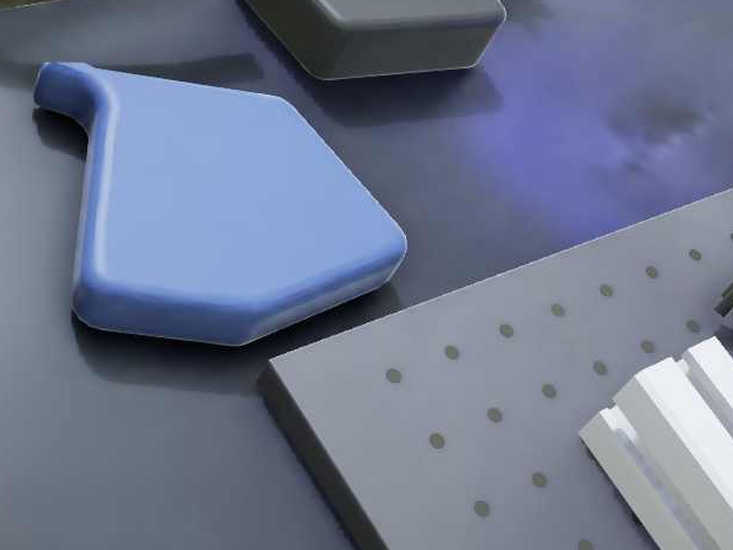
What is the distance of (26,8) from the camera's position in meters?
0.51

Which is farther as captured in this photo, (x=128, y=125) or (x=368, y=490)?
(x=128, y=125)

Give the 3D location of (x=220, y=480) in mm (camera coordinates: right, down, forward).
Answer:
(-43, 60, 425)

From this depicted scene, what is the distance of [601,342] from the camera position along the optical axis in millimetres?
498

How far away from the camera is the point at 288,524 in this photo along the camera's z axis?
0.42 meters

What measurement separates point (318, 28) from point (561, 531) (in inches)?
7.91

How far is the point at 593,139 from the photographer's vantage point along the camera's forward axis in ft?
1.91

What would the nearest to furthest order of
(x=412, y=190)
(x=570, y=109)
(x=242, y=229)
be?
(x=242, y=229) < (x=412, y=190) < (x=570, y=109)

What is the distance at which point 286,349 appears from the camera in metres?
0.46

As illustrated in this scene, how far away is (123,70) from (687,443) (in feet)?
0.75

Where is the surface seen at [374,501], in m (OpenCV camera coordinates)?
(0.002, 0.066, 0.426)

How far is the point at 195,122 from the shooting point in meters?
0.47

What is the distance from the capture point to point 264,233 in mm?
456

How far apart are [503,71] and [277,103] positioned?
0.419ft

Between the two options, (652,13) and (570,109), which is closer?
(570,109)

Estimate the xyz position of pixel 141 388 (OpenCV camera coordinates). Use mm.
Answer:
(-67, 34, 433)

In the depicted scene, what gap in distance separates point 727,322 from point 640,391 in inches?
3.92

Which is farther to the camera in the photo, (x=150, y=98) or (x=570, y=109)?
(x=570, y=109)

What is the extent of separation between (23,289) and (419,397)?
126 mm

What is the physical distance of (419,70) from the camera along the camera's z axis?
0.56 metres

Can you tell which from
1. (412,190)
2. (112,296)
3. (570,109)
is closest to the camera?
(112,296)

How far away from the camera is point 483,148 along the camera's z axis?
1.814 feet

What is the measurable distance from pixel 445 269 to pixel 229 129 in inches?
3.62
